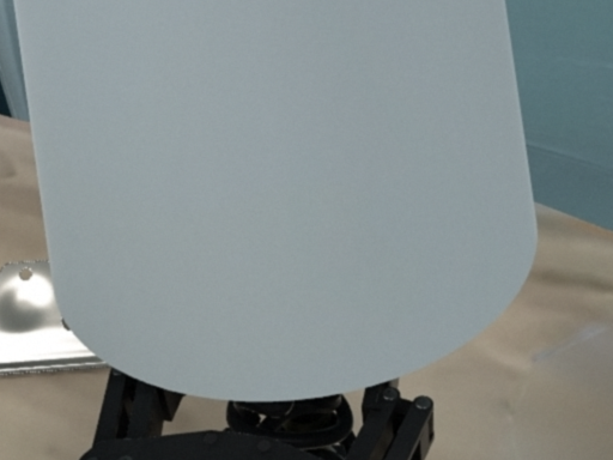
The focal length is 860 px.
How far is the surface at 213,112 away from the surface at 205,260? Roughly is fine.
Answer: about 4cm
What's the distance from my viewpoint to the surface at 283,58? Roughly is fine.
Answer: about 19cm
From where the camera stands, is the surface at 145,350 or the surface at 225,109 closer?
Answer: the surface at 225,109
